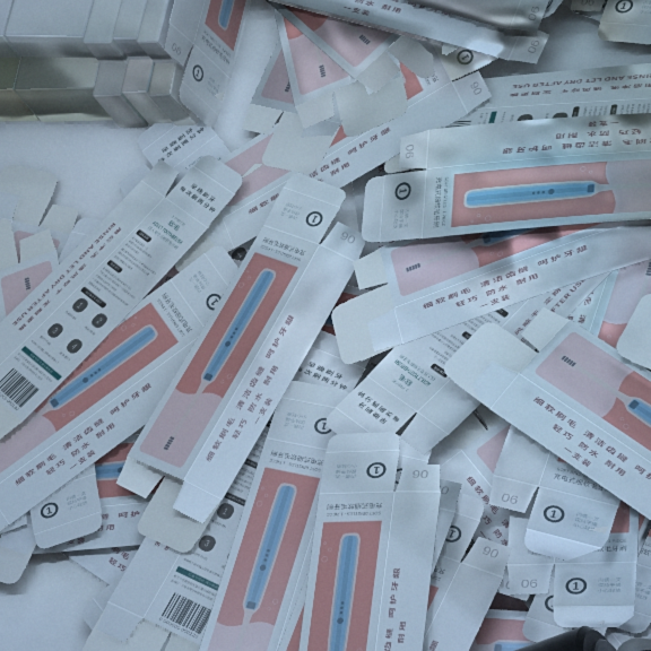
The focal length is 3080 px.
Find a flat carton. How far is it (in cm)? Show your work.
Position in the image: (244, 338)
Opposite edges: (141, 534), (342, 190)
Span in pixels = √((342 - 141)² + (534 - 190)²) = 398 px
Physical span ≈ 24.9 cm
Distance from the camera = focal length × physical span / span in pixels = 3080 × 24.9 / 398 = 192.7 cm
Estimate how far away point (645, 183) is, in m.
1.83
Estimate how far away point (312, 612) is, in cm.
177.0
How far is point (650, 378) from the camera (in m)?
1.77
